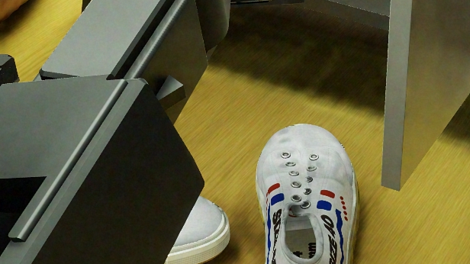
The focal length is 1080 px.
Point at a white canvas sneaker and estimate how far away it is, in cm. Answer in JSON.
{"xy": [315, 209], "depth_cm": 91.6}
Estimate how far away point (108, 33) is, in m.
0.60
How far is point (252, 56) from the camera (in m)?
1.22
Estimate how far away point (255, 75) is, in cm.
118.4
